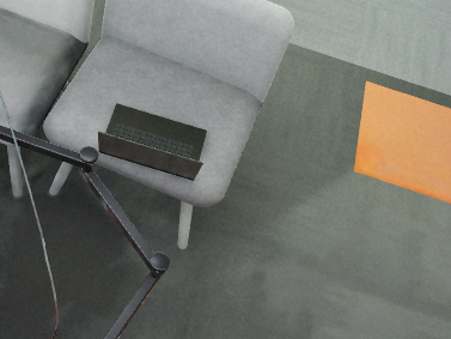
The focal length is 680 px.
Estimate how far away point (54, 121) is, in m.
2.392
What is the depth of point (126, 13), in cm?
257.4
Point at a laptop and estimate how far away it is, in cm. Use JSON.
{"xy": [178, 158], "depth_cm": 213.0}
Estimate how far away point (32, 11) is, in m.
2.627
